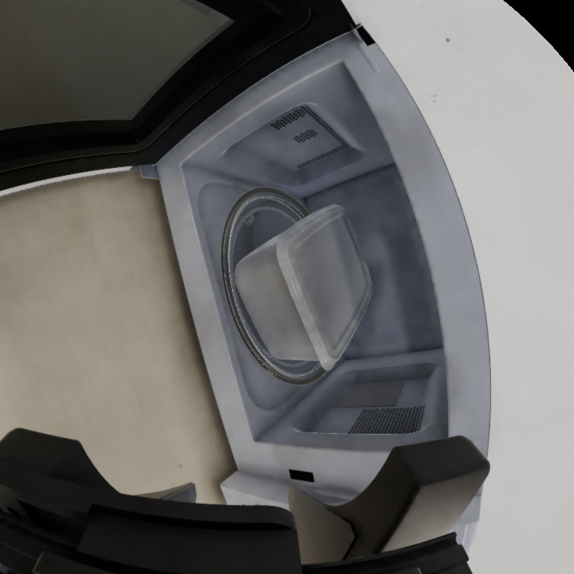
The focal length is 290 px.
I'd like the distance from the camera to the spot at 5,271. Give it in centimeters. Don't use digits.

Fourteen centimetres.

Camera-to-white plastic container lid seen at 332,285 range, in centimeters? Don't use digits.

Twenty-nine centimetres.

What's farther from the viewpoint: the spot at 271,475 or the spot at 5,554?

The spot at 271,475.

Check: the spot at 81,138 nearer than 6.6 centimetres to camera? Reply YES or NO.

NO.

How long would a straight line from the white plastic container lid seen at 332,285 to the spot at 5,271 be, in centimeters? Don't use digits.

Twenty-nine centimetres.

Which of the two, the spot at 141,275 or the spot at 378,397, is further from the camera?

The spot at 378,397.

